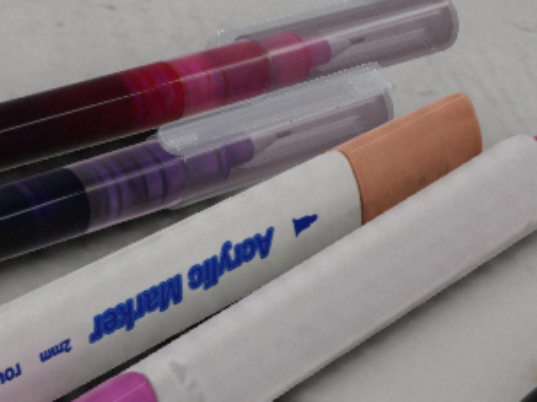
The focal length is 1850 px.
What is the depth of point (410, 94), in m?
0.31
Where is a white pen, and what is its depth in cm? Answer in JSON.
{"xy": [447, 243], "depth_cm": 26.2}
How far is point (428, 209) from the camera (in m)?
0.26
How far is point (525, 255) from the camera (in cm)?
27.8
